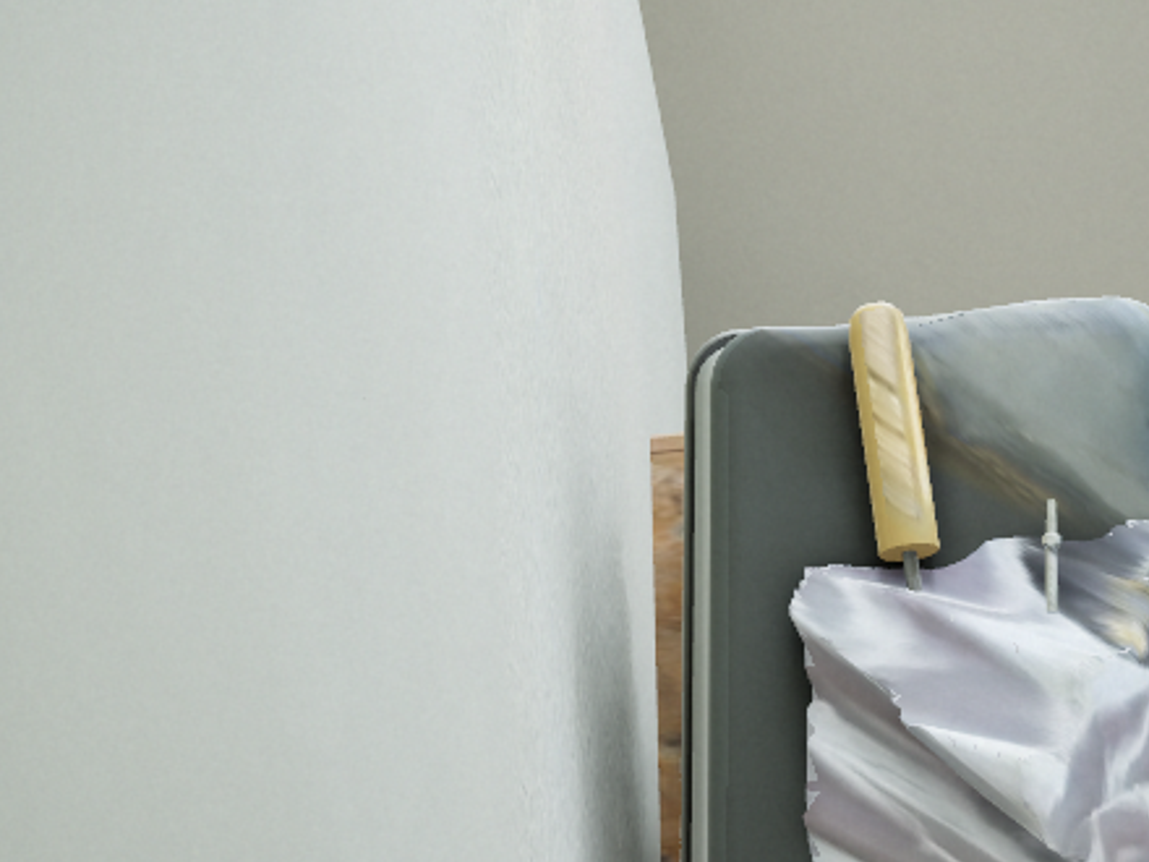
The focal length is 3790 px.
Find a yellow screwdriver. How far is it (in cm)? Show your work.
Position in the image: (886, 406)
Edges: (873, 303), (915, 592)
Size in pixels = sqrt((915 - 873)**2 + (592 - 303)**2) = 292 px
Actual size ~ 9.9 cm
Depth = focal length * actual size / size in pixels = 3790 * 9.9 / 292 = 128.5 cm
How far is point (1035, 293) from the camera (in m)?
2.20
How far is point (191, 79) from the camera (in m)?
0.64
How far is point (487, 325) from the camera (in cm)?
112.7
